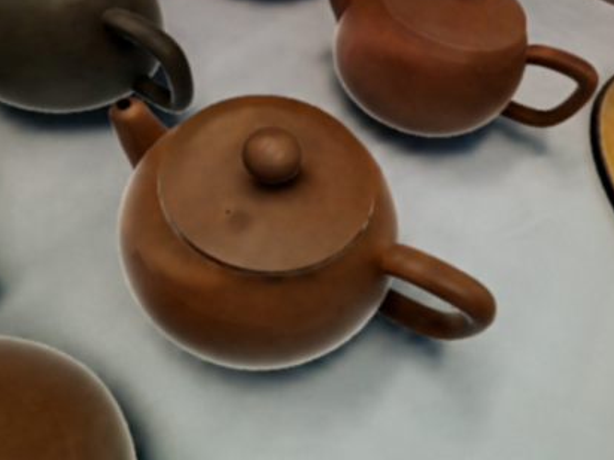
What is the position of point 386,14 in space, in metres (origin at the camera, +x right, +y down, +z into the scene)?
(0.028, -0.078, 0.127)

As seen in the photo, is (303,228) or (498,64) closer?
(303,228)

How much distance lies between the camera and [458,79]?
0.12 m

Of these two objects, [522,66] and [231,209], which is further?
[522,66]

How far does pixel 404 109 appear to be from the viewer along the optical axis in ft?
0.44

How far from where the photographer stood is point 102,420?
0.238ft

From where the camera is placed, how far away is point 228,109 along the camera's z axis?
0.290 feet

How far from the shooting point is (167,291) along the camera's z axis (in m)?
0.08

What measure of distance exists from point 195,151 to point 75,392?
2.23 inches

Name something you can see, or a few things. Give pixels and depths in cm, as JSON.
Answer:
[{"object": "red brown teapot", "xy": [377, 69], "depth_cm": 13.1}]

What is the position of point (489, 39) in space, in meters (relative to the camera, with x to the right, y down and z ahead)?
(0.063, -0.066, 0.123)

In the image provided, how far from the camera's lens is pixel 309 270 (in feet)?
0.24

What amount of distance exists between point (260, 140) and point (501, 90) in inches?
4.22

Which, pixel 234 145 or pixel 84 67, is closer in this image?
pixel 234 145

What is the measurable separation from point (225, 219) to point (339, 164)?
30 mm

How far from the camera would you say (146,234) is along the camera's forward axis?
0.08 meters

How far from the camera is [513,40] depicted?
0.13 metres

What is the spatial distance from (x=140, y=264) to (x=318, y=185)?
44 mm
